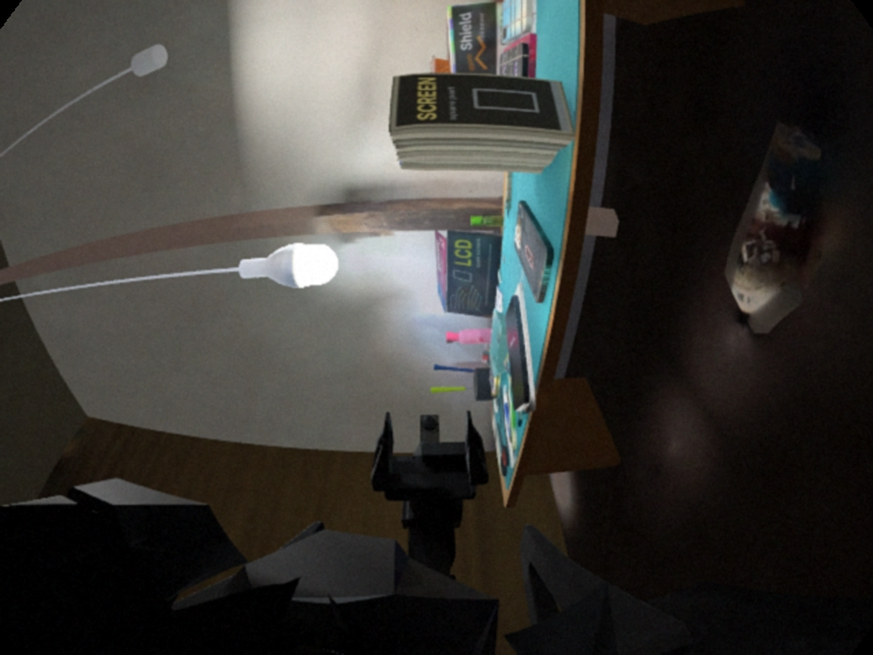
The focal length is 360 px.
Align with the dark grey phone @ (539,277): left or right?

right

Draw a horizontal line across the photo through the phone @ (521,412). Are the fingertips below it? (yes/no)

yes

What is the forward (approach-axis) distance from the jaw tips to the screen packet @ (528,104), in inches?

9.0 inches

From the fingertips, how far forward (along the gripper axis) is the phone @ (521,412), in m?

0.352 meters

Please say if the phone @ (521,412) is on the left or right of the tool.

right

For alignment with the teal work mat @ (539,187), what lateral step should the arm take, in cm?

right by 12.8 centimeters

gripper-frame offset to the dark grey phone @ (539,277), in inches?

right by 4.8 inches; up by 2.3 inches; forward by 11.9 inches

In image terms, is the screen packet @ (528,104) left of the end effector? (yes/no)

no

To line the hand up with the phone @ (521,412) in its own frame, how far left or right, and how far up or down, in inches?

right by 4.9 inches; down by 5.4 inches

